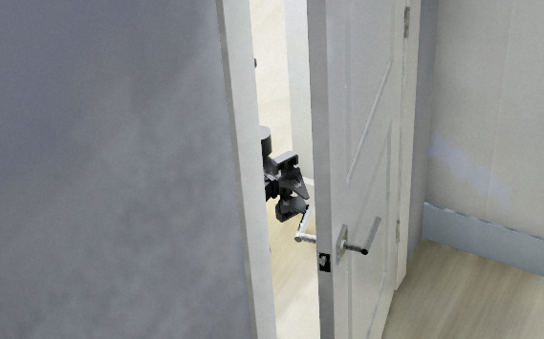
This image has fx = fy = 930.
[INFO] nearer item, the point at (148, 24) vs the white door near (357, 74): The point at (148, 24)
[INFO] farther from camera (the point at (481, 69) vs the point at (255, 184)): The point at (481, 69)
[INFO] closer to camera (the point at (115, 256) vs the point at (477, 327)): The point at (115, 256)
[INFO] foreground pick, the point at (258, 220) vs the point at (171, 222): The point at (171, 222)
